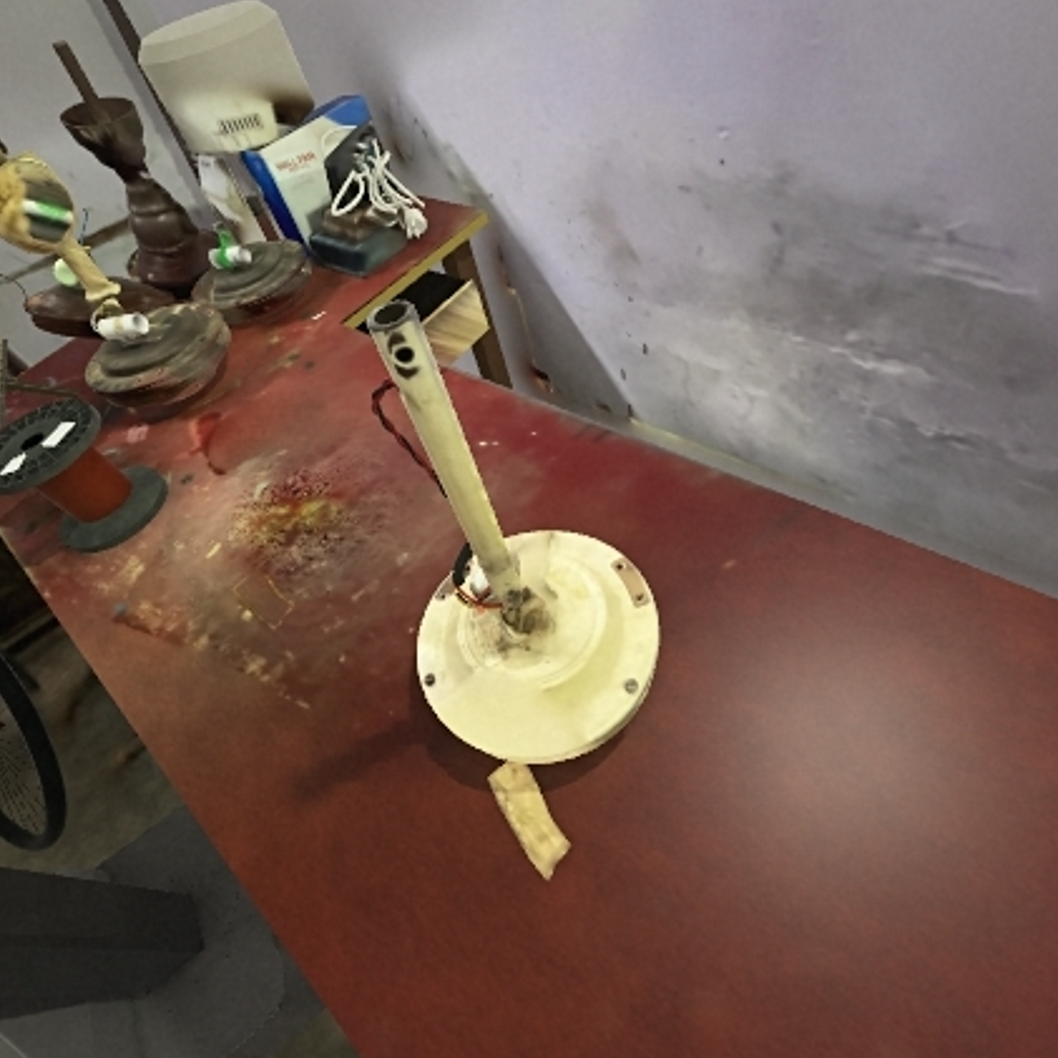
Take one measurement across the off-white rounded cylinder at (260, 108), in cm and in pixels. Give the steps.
Actual size ≈ 24.0 cm
Edges: (190, 150), (306, 82)
Size in pixels = sqrt((306 - 190)^2 + (150 - 82)^2) = 134 px
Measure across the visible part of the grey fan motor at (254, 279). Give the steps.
Actual size ≈ 16.5 cm
Edges: (211, 265), (296, 294)
Size in pixels = sqrt((296 - 211)^2 + (294 - 265)^2) = 90 px
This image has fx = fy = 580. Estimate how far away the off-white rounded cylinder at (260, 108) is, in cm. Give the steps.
Distance = focal length * actual size / size in pixels = 580 * 24.0 / 134 = 103.9 cm
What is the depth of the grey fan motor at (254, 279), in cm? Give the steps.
Distance = focal length * actual size / size in pixels = 580 * 16.5 / 90 = 106.3 cm
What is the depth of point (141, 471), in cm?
80.9
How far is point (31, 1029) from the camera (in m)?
0.953
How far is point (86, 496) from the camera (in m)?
0.723
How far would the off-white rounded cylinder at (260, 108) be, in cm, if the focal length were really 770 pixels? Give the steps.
Distance = focal length * actual size / size in pixels = 770 * 24.0 / 134 = 137.9 cm
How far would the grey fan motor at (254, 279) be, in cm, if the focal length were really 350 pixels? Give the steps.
Distance = focal length * actual size / size in pixels = 350 * 16.5 / 90 = 64.2 cm
